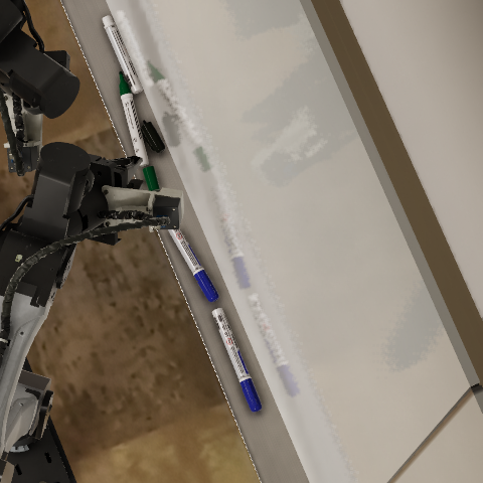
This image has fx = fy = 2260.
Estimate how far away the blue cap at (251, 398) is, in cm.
277.7
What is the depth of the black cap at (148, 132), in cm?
307.6
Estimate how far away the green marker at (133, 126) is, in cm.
305.2
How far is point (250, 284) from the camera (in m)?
2.649
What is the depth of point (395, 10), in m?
1.546
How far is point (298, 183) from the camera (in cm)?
203.1
